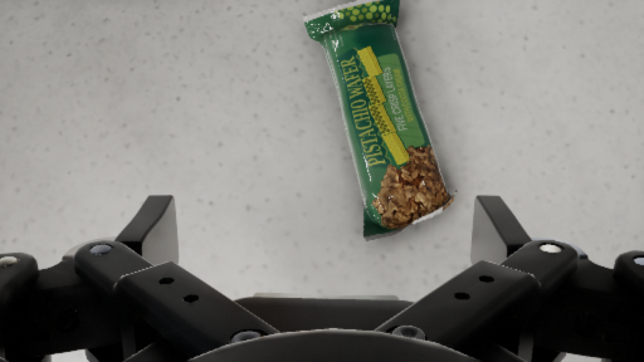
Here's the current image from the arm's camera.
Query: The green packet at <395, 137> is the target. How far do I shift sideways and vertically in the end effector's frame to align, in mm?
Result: right 37, then down 15
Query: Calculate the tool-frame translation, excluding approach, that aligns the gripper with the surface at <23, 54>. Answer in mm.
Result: left 170, then up 20
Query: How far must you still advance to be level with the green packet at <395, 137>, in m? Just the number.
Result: 0.144
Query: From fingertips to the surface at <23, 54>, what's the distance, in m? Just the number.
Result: 0.258
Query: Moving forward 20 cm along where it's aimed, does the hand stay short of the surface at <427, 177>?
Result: Nope
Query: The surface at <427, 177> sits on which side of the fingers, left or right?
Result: right
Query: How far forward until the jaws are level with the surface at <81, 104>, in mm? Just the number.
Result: 178
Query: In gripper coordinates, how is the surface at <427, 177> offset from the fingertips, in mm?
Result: right 52, then down 34, then forward 134
